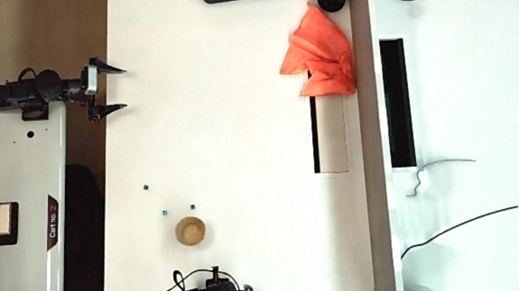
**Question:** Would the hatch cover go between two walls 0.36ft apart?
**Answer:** Yep.

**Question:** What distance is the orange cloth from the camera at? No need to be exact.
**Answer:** 8ft.

